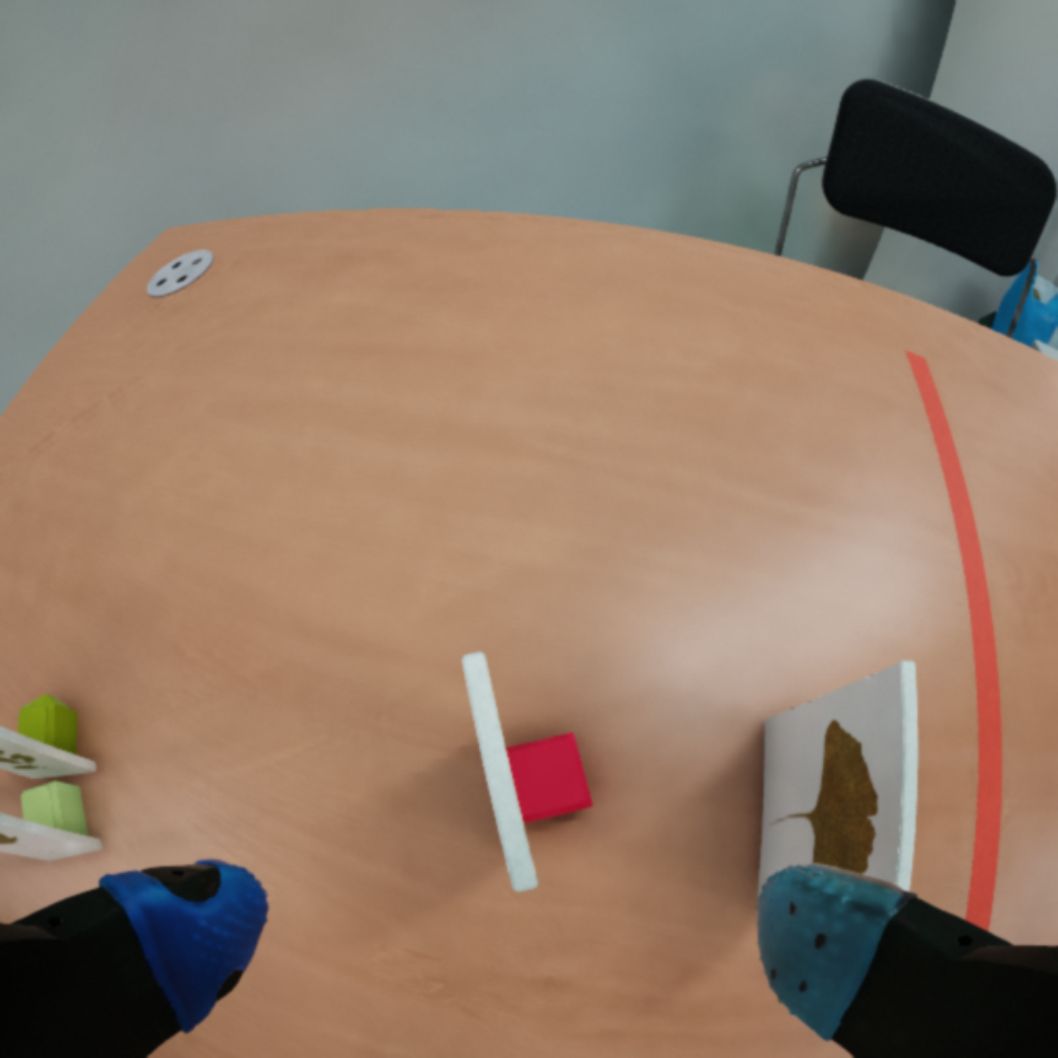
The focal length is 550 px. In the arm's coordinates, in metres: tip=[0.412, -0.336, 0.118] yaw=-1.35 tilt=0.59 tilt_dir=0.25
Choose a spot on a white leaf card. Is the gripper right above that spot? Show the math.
White leaf card: at (52, 830)
Where the gripper would land: (515, 889)
Offset right in the image ≈ -0.220 m
Offset up in the image ≈ -0.025 m (measured in the arm's xy plane; from this camera angle, the point appears above the landing spot)
Image right, in the arm's axes = (cos(yaw), sin(yaw)) = (cos(-1.35), sin(-1.35)) = (0.219, -0.976)
Image up, in the arm's axes = (-sin(yaw), cos(yaw)) = (0.976, 0.219)
Move = offset right * image right + offset up * image up = -0.220 * (0.219, -0.976) + (-0.025) * (0.976, 0.219) = (-0.073, 0.209) m
Goal = tip + move = (0.412, -0.336) + (-0.073, 0.209) = (0.339, -0.127) m
Length of the move = sqrt((-0.073)^2 + 0.209^2) = 0.221 m
Lined up (within 0.02 m)? 0.221 >= 0.02, so no
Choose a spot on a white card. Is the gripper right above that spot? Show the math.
White card: at (37, 749)
Where the gripper would land: (515, 889)
Offset right in the image ≈ -0.231 m
Offset up in the image ≈ 0.012 m
Image right, in the arm's axes = (cos(yaw), sin(yaw)) = (cos(-1.35), sin(-1.35)) = (0.219, -0.976)
Image up, in the arm's axes = (-sin(yaw), cos(yaw)) = (0.976, 0.219)
Move = offset right * image right + offset up * image up = -0.231 * (0.219, -0.976) + 0.012 * (0.976, 0.219) = (-0.039, 0.228) m
Goal = tip + move = (0.412, -0.336) + (-0.039, 0.228) = (0.373, -0.108) m
Length of the move = sqrt((-0.039)^2 + 0.228^2) = 0.231 m
Lined up (within 0.02 m)? 0.231 >= 0.02, so no
